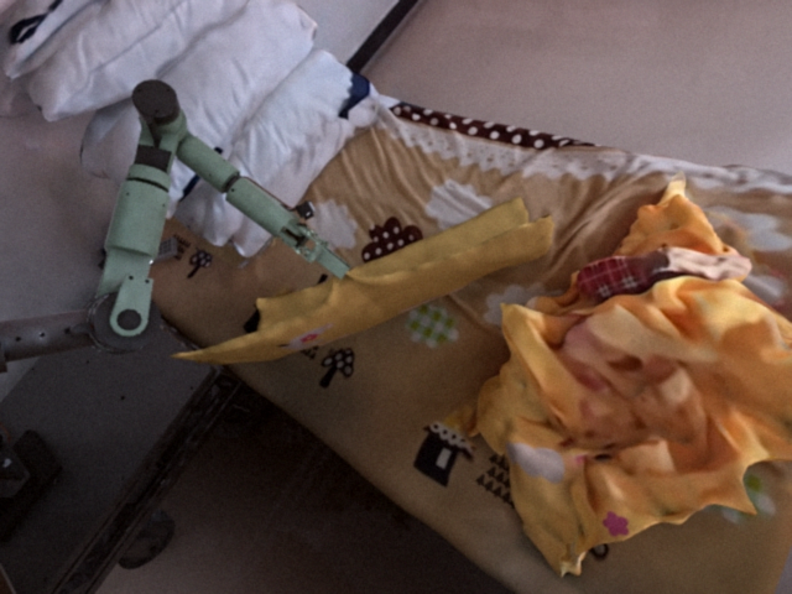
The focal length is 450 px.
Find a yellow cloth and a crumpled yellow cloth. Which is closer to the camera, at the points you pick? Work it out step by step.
Yellow cloth: at (499, 227), depth ≈ 104.9 cm
Crumpled yellow cloth: at (562, 391), depth ≈ 74.9 cm
Depths: 74.9 < 104.9
Closer to the camera: crumpled yellow cloth
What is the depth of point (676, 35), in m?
1.538
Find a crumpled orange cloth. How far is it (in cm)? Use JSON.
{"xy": [675, 208], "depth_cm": 80.6}
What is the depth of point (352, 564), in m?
1.098
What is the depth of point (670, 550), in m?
0.677
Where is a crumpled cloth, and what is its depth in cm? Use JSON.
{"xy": [699, 292], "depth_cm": 65.7}
